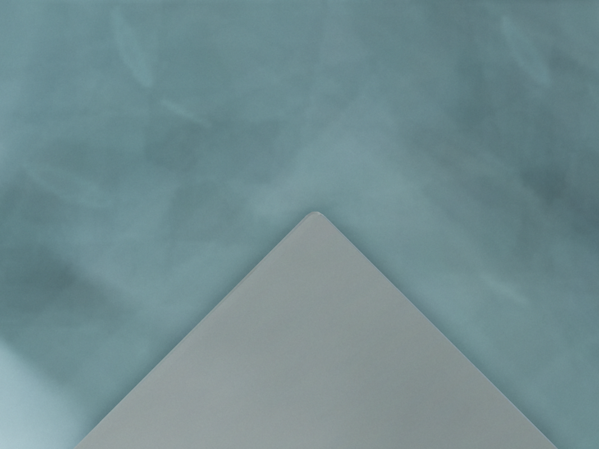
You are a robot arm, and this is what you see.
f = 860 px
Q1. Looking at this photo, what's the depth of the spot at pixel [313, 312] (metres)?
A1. approximately 0.076 m

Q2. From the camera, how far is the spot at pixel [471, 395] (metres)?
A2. approximately 0.076 m

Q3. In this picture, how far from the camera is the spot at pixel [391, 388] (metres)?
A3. approximately 0.076 m

